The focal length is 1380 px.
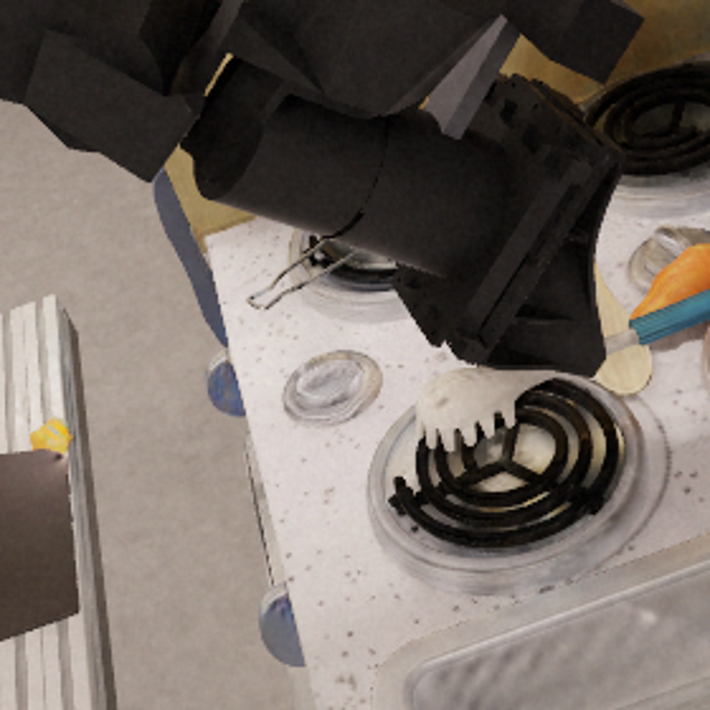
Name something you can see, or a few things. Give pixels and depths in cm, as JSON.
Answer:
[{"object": "stove knob", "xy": [325, 384], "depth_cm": 70.8}, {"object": "cooking utensil", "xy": [475, 394], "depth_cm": 58.7}]

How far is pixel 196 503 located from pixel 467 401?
101.8 cm

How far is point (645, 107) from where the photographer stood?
0.803 metres

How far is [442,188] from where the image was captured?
50.1cm

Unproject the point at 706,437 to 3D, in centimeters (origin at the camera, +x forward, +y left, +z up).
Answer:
(62.8, -15.9, -3.7)

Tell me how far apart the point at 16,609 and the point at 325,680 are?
147mm

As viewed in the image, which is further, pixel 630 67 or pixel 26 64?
pixel 630 67

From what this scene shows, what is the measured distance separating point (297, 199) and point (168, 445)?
3.934ft

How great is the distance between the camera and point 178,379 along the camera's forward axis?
5.709 ft

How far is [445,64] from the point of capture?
1.480ft

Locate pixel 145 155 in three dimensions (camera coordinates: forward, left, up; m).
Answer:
(0.463, 0.070, 0.066)

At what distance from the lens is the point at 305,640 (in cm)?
60.4

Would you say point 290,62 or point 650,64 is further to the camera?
point 650,64

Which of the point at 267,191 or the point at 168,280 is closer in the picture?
the point at 267,191

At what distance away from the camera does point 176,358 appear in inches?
69.75

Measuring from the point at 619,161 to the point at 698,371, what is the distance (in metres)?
0.178

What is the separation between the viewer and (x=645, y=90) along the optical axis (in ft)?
2.661

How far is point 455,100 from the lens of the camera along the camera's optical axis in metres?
0.505
